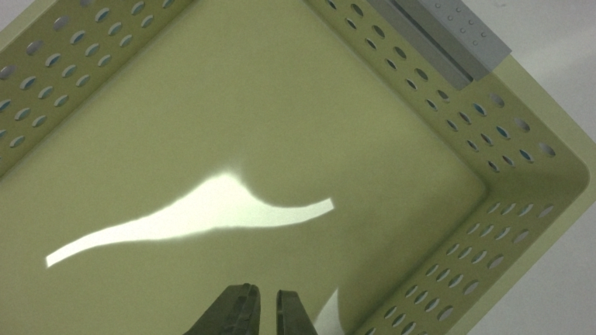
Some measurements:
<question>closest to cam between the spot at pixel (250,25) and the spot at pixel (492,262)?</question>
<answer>the spot at pixel (492,262)</answer>
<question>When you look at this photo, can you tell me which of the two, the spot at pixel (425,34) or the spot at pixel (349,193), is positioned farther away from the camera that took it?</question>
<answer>the spot at pixel (349,193)</answer>
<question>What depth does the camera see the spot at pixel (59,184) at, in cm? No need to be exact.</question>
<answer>28 centimetres</answer>
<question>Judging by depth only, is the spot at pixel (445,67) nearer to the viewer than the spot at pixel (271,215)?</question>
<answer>yes</answer>
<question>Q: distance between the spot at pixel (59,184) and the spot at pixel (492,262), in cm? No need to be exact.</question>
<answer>22 centimetres</answer>
